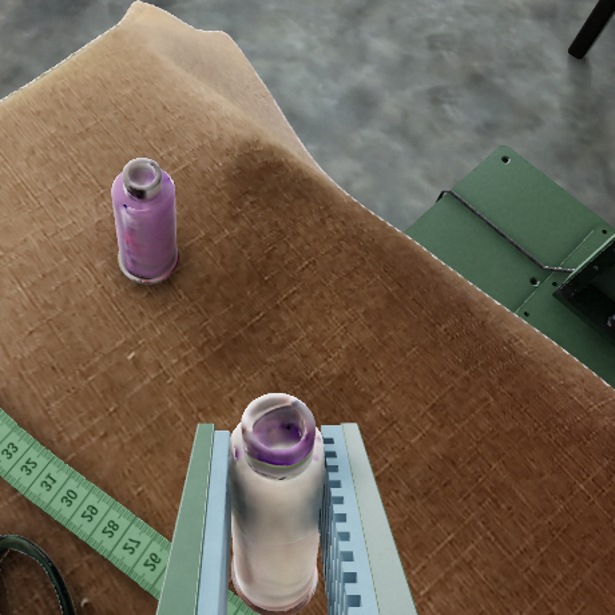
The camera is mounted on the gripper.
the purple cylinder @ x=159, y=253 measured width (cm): 2.4
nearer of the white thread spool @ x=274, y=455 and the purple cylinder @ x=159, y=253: white thread spool
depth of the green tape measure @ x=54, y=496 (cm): 25.2
